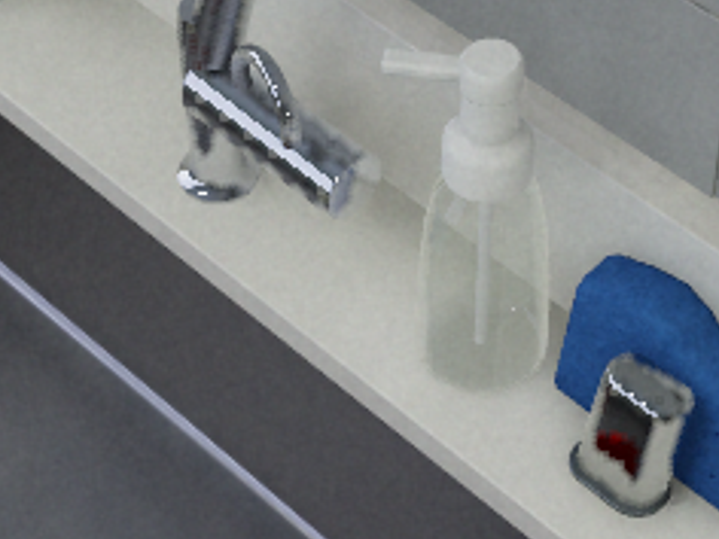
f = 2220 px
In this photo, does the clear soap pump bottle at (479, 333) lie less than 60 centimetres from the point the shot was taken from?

No.

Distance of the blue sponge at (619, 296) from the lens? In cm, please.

About 95.5 centimetres.

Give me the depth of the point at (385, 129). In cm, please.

About 106.8 centimetres.

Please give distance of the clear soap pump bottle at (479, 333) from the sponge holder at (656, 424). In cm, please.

About 8.8 centimetres.

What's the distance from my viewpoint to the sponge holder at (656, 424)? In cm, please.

About 93.4 centimetres.

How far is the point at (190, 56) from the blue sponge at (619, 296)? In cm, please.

About 22.8 centimetres.

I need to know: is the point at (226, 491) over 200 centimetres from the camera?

No.

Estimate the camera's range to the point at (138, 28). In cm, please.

About 117.0 centimetres.

